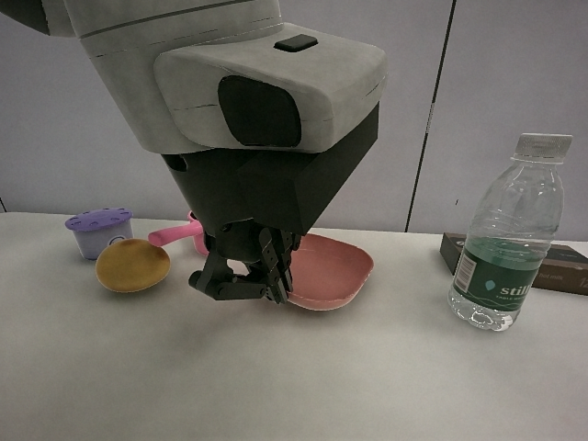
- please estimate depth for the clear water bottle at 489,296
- ~22.6 cm
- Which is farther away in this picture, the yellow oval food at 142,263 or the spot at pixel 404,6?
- the spot at pixel 404,6
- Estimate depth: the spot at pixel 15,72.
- ~40.7 cm
